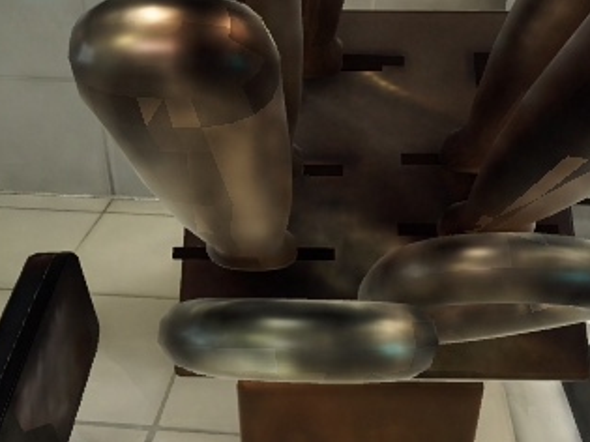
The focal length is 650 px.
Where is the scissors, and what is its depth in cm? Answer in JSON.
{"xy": [572, 278], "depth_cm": 8.2}
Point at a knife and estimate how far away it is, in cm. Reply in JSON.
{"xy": [575, 132], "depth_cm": 9.6}
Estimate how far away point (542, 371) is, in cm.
17.3
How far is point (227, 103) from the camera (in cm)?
7.1
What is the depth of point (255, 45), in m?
0.069
